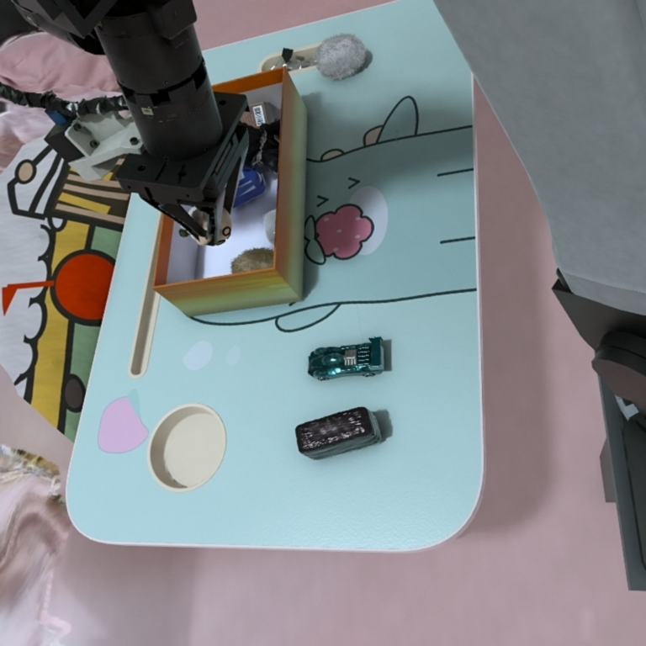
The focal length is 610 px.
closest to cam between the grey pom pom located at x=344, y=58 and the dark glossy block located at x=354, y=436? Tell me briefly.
the dark glossy block
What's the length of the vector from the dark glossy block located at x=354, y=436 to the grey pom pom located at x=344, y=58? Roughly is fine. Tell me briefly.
42 cm
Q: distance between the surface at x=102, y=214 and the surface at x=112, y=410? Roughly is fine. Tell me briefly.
About 24 cm, straight-line.
